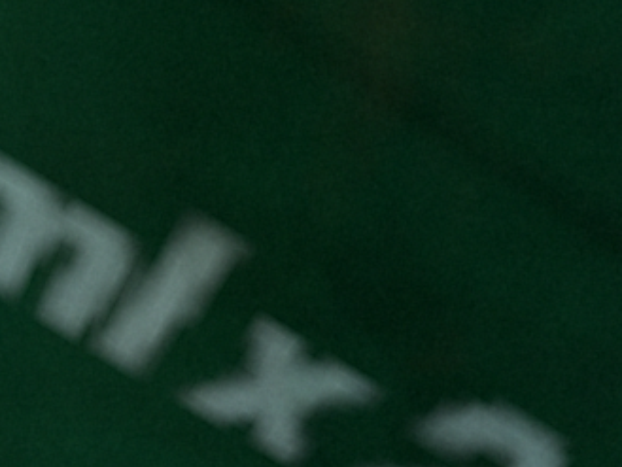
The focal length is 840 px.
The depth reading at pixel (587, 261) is 4 cm.
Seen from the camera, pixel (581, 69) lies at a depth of 4 cm.
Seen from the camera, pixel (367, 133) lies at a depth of 4 cm.
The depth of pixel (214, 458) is 5 cm.
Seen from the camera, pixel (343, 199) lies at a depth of 4 cm.
